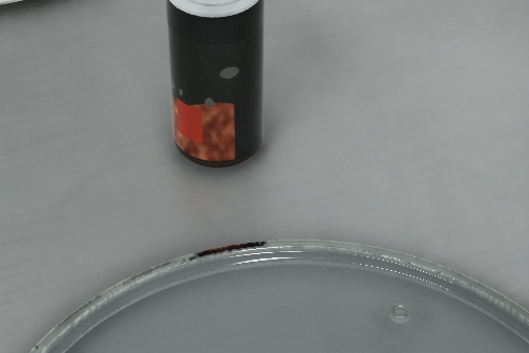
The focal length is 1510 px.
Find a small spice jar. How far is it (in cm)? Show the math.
Pixel: (205, 122)
Edge pixels: (171, 95), (263, 95)
Span in the image = 263 − 171 = 92 px
Actual span ≈ 4.0 cm
Distance = focal length × actual span ÷ span in the image = 1510 × 4.0 ÷ 92 = 65.7 cm
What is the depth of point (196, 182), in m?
0.665
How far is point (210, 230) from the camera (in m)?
0.643
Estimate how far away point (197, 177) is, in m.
0.667
